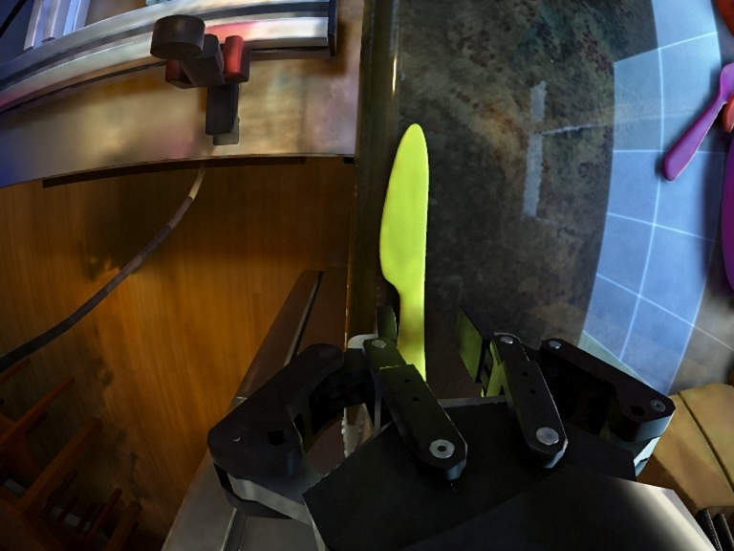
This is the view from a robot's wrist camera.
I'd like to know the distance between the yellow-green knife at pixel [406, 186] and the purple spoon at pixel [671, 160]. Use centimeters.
About 17.4 cm.

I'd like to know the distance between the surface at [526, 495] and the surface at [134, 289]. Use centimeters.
About 141.3 cm.

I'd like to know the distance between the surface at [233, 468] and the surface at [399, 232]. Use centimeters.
About 12.2 cm.

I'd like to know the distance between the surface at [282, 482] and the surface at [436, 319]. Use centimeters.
About 12.5 cm.

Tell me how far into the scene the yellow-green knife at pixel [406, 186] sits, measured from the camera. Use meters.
Looks like 0.156 m.

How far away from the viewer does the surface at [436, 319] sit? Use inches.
It's 7.1 in away.

